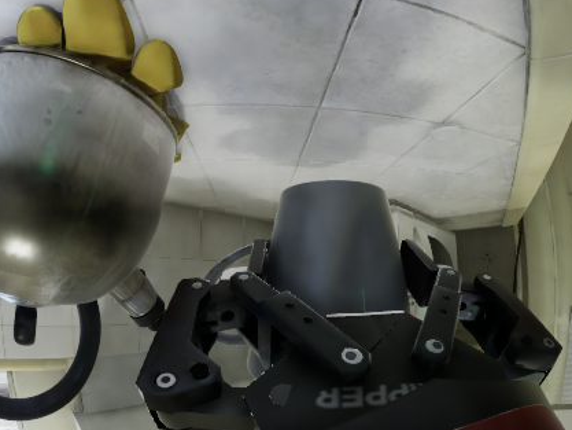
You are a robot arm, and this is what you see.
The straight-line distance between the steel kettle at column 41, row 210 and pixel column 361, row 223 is 149 millimetres.
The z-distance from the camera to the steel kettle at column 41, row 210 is 100 millimetres.
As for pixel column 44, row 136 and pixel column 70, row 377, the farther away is pixel column 70, row 377.
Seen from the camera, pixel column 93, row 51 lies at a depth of 114 millimetres.
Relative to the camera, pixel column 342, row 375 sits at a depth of 66 millimetres.
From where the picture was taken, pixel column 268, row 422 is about 59 millimetres away.
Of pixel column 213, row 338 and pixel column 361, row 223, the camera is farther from pixel column 361, row 223.
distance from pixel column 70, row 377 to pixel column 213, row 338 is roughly 169 millimetres
